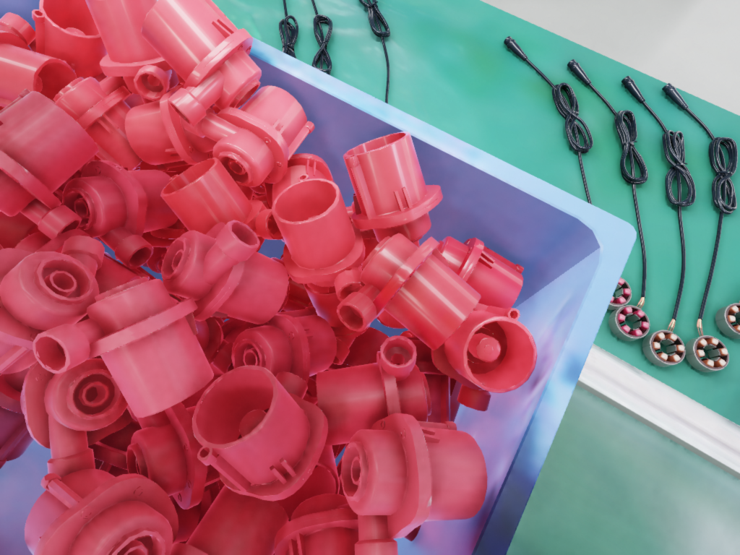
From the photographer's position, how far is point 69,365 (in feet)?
0.66

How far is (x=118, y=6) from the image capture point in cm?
28.5

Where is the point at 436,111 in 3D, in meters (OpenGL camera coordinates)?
(0.086, 0.213, -0.555)

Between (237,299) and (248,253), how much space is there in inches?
1.42

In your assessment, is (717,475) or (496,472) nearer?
(496,472)

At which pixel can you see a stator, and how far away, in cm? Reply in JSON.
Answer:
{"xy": [648, 344], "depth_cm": 44.1}

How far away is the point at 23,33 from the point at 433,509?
0.43 meters

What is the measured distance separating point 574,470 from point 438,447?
0.28 meters

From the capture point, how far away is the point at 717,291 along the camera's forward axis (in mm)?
479

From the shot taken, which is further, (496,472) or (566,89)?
(566,89)

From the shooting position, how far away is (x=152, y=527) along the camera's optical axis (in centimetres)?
19.7

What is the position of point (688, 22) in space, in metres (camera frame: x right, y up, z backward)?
(1.242, 0.997, -1.690)

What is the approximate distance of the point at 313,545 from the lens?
8.52 inches

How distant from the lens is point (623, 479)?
419 millimetres

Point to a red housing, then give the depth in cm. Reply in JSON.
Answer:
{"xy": [405, 194], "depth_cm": 26.4}

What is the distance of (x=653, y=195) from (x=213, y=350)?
522 mm

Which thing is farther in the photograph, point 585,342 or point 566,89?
point 566,89

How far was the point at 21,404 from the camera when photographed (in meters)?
0.26

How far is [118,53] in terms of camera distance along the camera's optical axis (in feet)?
1.00
